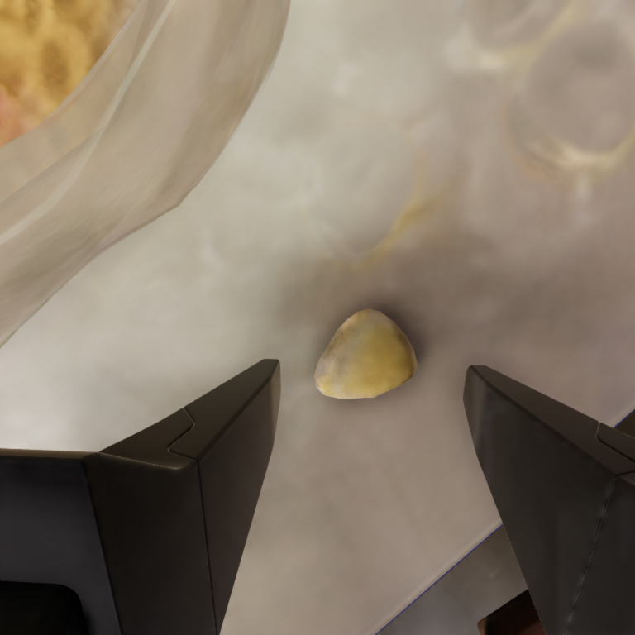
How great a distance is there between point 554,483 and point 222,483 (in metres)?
0.053

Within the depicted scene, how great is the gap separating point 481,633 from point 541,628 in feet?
0.175

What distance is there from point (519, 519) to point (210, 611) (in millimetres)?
56

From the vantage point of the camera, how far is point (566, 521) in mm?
69

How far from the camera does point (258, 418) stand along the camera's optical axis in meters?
0.089

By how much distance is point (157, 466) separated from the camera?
0.051 meters

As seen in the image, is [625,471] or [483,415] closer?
[625,471]

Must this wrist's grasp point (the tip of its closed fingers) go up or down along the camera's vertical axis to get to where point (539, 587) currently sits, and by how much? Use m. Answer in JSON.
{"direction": "down", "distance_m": 0.030}

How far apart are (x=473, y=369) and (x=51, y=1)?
128mm

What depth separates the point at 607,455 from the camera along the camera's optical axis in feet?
0.210

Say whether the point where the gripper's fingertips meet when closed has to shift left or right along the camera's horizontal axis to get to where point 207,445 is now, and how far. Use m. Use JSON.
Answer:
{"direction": "left", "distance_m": 0.030}

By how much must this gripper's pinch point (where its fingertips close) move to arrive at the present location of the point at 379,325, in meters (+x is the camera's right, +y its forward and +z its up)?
(0.003, 0.005, 0.014)

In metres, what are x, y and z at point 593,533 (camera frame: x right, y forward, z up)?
(0.039, 0.063, -0.031)

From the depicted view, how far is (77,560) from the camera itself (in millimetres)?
42

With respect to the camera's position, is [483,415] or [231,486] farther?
[483,415]

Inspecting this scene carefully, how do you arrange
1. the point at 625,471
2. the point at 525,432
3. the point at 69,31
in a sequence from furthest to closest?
1. the point at 69,31
2. the point at 525,432
3. the point at 625,471

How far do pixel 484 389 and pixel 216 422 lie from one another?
0.188 ft

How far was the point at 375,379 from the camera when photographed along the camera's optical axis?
12.0 centimetres

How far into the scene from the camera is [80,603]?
4.4cm

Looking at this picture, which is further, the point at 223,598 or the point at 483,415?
the point at 483,415

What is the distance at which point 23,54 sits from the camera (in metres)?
0.106

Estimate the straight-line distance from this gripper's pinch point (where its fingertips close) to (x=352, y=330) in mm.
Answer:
15

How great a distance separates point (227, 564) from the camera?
7.7 centimetres

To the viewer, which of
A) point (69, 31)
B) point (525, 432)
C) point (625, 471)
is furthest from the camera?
point (69, 31)

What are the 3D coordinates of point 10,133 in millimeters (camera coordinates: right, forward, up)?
(-75, 110, 45)

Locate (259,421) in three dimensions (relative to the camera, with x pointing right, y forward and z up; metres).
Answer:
(-0.012, 0.089, -0.021)
